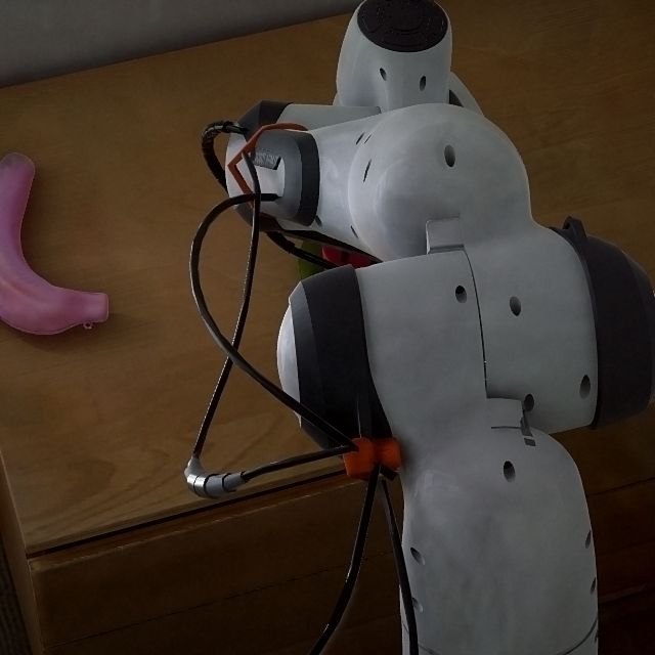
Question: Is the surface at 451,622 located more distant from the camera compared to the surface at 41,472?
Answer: no

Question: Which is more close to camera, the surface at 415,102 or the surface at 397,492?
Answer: the surface at 415,102

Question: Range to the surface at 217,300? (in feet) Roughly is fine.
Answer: 6 ft

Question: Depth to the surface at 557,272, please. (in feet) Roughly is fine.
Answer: 3 ft

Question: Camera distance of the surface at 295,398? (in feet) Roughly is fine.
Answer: 3 ft

